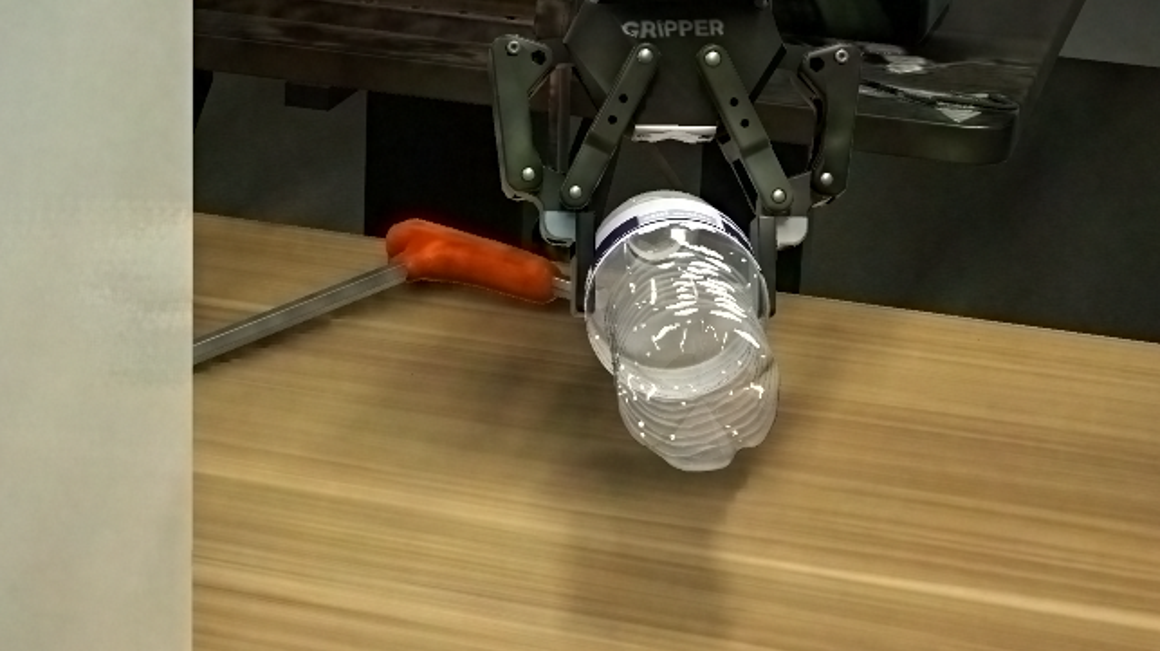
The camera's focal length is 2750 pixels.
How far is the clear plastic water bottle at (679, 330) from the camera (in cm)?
100.3
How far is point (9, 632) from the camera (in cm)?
67.7
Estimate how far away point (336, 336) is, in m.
1.19
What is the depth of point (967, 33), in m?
1.43
